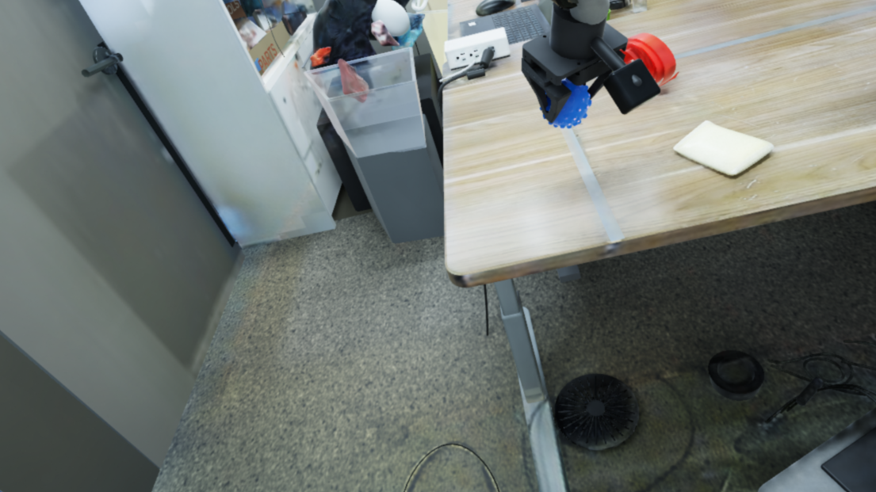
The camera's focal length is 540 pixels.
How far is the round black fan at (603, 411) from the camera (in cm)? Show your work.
Physical size ≈ 21.6 cm
Opposite edges: (555, 411), (638, 411)
Size in the image = 638 - 555 = 83 px
Distance from the camera = focal length × physical size / size in the image = 540 × 21.6 / 83 = 140.5 cm
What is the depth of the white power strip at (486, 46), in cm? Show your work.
Physical size ≈ 13.9 cm
Opposite edges: (446, 56), (508, 41)
Size in the image = √((508 - 446)² + (56 - 41)²) = 64 px
Distance from the camera = focal length × physical size / size in the image = 540 × 13.9 / 64 = 117.3 cm
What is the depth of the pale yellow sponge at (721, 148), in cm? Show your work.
Physical size ≈ 10.8 cm
Opposite edges: (685, 136), (757, 161)
Size in the image = √((757 - 685)² + (161 - 136)²) = 76 px
Distance from the camera = focal length × physical size / size in the image = 540 × 10.8 / 76 = 76.7 cm
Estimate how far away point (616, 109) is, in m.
0.922
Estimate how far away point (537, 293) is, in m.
1.818
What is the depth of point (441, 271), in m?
2.009
